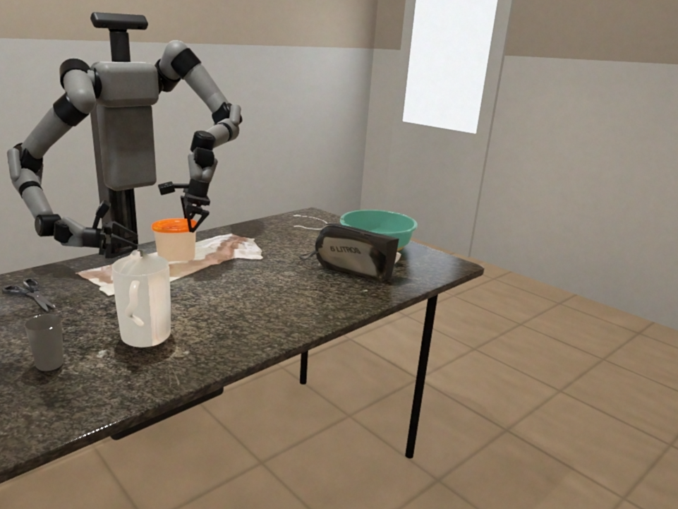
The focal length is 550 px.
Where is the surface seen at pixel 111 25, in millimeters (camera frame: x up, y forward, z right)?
(709, 1668, -705)

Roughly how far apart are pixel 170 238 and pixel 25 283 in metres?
0.408

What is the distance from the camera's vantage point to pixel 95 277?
1.511 m

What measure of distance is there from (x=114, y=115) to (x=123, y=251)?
52.6 centimetres

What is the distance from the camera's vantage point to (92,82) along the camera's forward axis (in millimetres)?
1666

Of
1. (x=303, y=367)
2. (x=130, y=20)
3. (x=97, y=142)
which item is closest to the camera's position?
(x=130, y=20)

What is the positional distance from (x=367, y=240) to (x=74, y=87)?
0.971m

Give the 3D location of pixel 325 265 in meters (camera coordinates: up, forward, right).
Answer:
(-0.035, 1.682, -0.042)

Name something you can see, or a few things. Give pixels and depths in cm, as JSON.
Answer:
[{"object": "dark gray tumbler", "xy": [51, 356], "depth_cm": 107.4}, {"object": "beige container", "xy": [173, 246], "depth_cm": 154.4}, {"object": "frosted plastic pitcher", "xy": [136, 311], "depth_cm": 115.6}, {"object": "bag", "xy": [350, 254], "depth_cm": 162.8}]

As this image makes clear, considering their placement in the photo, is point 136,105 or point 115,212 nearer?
point 136,105

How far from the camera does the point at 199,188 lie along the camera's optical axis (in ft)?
4.985

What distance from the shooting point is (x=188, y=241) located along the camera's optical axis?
155.3 cm

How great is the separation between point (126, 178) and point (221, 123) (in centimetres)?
40.7

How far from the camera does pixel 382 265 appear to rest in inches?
63.00

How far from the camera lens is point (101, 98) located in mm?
1690

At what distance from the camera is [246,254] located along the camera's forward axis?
5.691 feet

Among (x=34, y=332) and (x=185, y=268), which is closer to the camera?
(x=34, y=332)

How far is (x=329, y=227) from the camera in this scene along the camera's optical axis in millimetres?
1652
